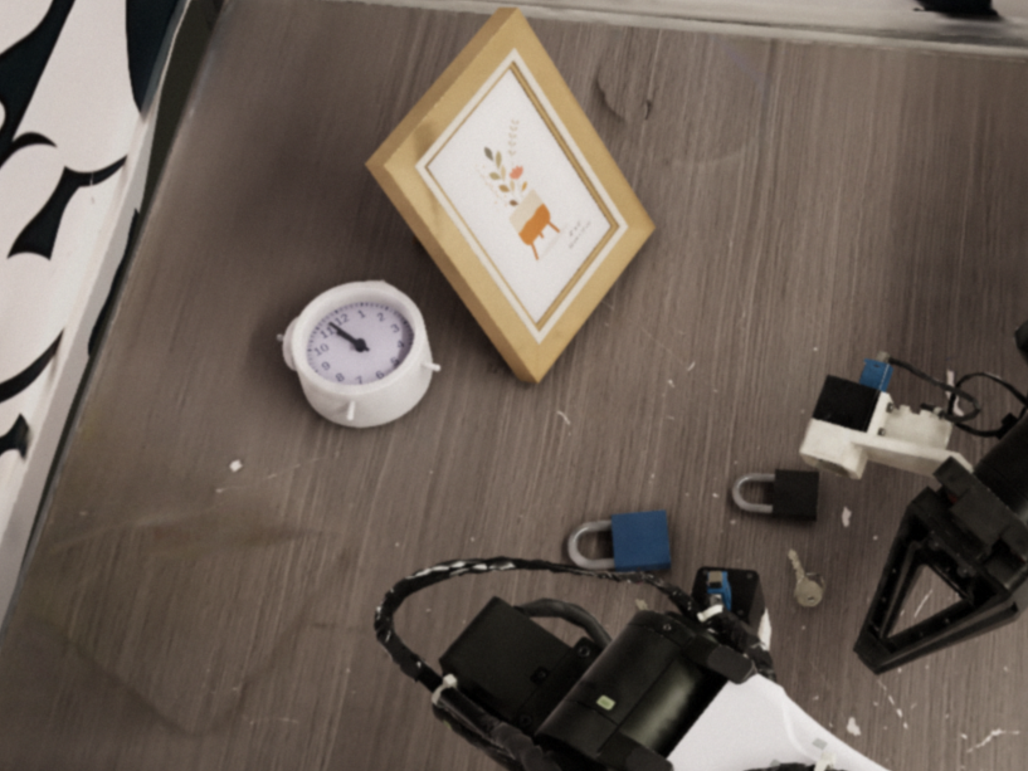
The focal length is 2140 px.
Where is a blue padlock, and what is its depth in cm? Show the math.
Pixel: (641, 552)
Edges: (567, 548), (667, 539)
Size in the image = sqrt((667 - 567)^2 + (548 - 539)^2) = 100 px
Actual size: about 6.2 cm
Depth = focal length * actual size / size in the image = 2140 * 6.2 / 100 = 132.7 cm
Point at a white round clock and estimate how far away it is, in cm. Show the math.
Pixel: (345, 352)
Edges: (326, 290), (399, 417)
Size in the image = sqrt((399 - 326)^2 + (417 - 290)^2) = 146 px
Actual size: about 9.5 cm
Depth = focal length * actual size / size in the image = 2140 * 9.5 / 146 = 139.2 cm
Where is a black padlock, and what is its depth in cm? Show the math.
Pixel: (792, 488)
Edges: (732, 491), (817, 496)
Size in the image = sqrt((817 - 732)^2 + (496 - 491)^2) = 85 px
Actual size: about 5.3 cm
Depth = focal length * actual size / size in the image = 2140 * 5.3 / 85 = 133.4 cm
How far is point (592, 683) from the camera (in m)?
0.842
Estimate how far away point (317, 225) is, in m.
1.470
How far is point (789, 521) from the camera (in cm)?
132.1
